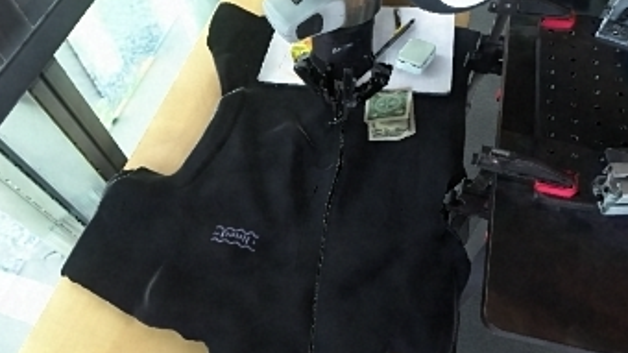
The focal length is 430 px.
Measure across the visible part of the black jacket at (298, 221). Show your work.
True size ≈ 48.5 cm
Edge pixels: (99, 201), (459, 238)
Size in pixels = √((459 - 99)² + (238 - 201)²) = 362 px
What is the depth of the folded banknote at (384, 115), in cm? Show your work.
True size ≈ 7.1 cm
Edge pixels: (364, 117), (413, 113)
Size in pixels = √((413 - 364)² + (117 - 113)²) = 49 px
Distance from the camera = focal length · true size / size in pixels = 430 · 7.1 / 49 = 62.3 cm
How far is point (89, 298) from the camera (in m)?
0.574
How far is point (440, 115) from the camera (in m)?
0.628
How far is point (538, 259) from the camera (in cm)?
44.1
